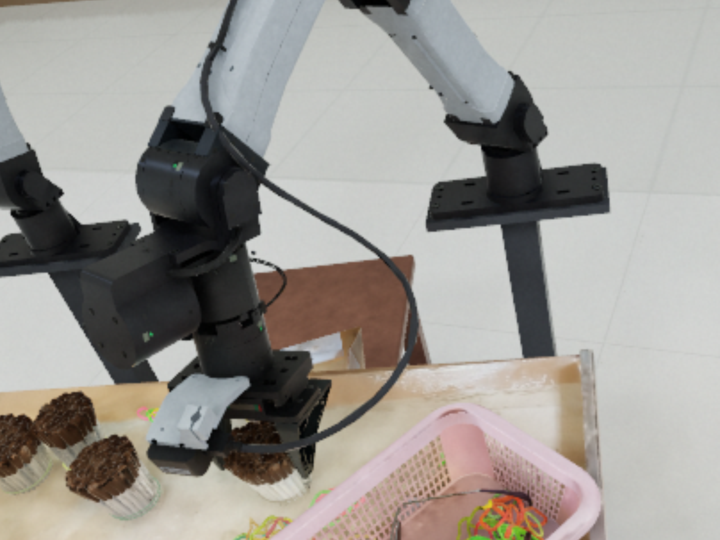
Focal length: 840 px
(1) What's the distance to the coloured rubber bands located at [248, 537] from the camera position?
1. 68.6 cm
2. 135.3 cm
3. 96.3 cm
Solution: 1. 68.6 cm
(2) I want the one farther from the camera, the surface at [111, 239] or the surface at [209, 357].
1. the surface at [111, 239]
2. the surface at [209, 357]
Solution: 1. the surface at [111, 239]
(3) The surface at [489, 173] or the surface at [250, 225], farther from camera?
1. the surface at [489, 173]
2. the surface at [250, 225]
Solution: 1. the surface at [489, 173]
(4) Between the surface at [116, 487] and the surface at [515, 277], which is further from where the shot was taken?
1. the surface at [515, 277]
2. the surface at [116, 487]
Solution: 1. the surface at [515, 277]
(5) Tell me the distance between the camera and the surface at [246, 296].
1. 63.2 cm
2. 97.3 cm
3. 230.6 cm
4. 149.8 cm
Solution: 1. 63.2 cm
